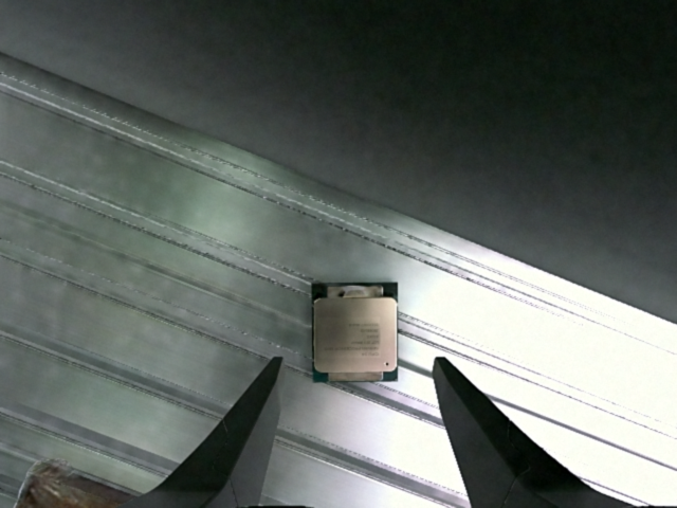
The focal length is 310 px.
### Does the cpu seen at (343, 355) fall at a range of less than 30cm from the camera? Yes or no?
yes

### Please tell me the depth of the point at (502, 309) as seen from the camera. Roughly is fine.
16cm

### Which object lies further away from the lens, the point at (629, 67) or the point at (444, 474)?
the point at (444, 474)

### Estimate the distance that separates the cpu seen at (343, 355) and the point at (455, 358). Roughly is fine.
6cm

### Give the depth of the point at (427, 61) relative to the camera. Roughly is fine.
4cm

### The point at (455, 358): less than 7cm from camera? Yes or no?
no

